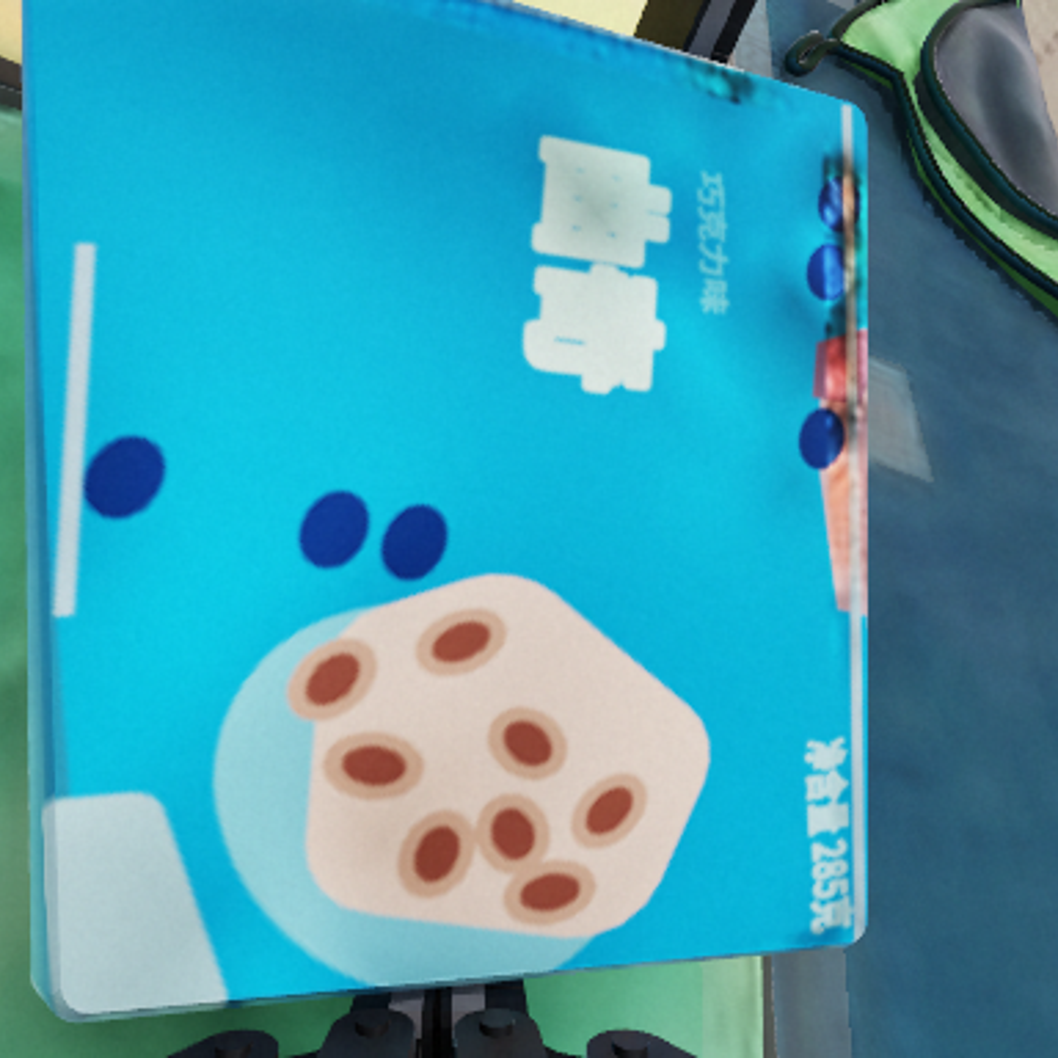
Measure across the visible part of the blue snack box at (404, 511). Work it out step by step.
Physical size: about 14.2 cm
Endpoints: (24, 511), (867, 511)
Size in the image = 867 - 24 = 843 px
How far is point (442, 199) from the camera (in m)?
0.142
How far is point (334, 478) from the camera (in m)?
0.133
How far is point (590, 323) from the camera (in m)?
0.151
